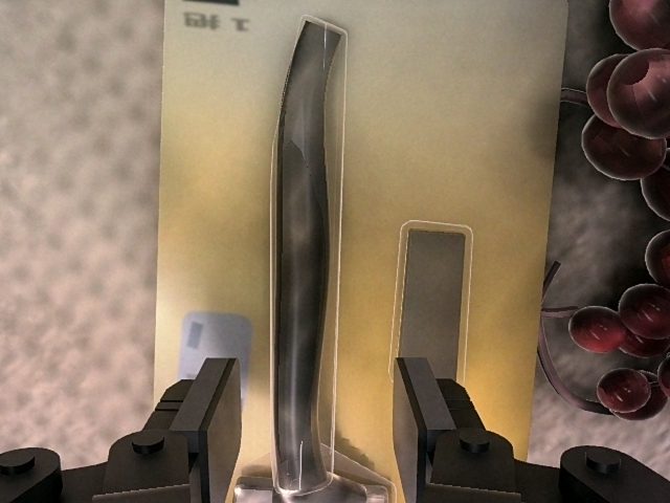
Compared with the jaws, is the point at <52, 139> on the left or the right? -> left
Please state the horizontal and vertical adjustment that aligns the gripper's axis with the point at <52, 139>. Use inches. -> 2.4 inches left, 2.2 inches up
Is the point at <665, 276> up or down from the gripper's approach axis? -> up
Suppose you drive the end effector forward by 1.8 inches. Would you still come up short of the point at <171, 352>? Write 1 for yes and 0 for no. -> 0
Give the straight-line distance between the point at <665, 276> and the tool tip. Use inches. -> 3.3 inches
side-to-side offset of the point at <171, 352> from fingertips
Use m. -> 0.036 meters left
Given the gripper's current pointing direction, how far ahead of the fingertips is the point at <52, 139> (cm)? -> 2.4 centimeters
